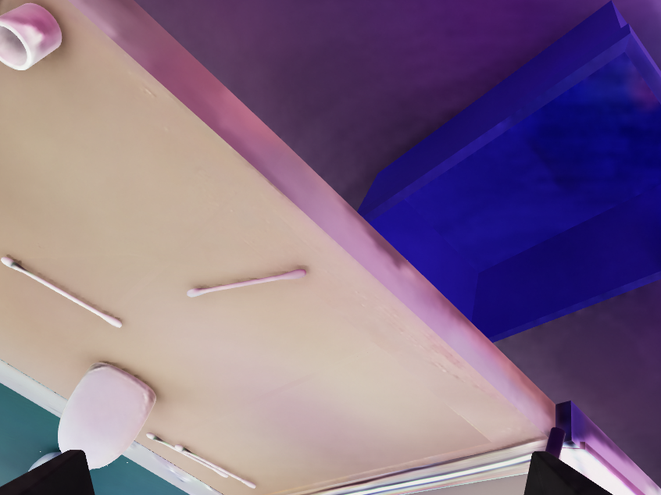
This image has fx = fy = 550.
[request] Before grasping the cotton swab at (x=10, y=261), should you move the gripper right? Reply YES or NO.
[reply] NO
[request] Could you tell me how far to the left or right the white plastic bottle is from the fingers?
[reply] 143 mm left
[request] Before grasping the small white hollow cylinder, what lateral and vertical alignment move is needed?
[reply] 107 mm left, then 81 mm up
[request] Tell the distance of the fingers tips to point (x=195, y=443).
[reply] 330 mm
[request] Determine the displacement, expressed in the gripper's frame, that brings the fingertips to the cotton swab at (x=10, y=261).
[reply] 175 mm left, then 31 mm down, then 194 mm forward
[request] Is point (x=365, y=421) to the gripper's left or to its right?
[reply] right
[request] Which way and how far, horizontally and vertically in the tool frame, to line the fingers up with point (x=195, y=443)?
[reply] 104 mm left, then 198 mm down
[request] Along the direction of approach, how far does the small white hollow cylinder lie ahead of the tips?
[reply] 123 mm
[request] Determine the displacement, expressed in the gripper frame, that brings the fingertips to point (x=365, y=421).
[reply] 20 mm right, then 128 mm down, then 177 mm forward
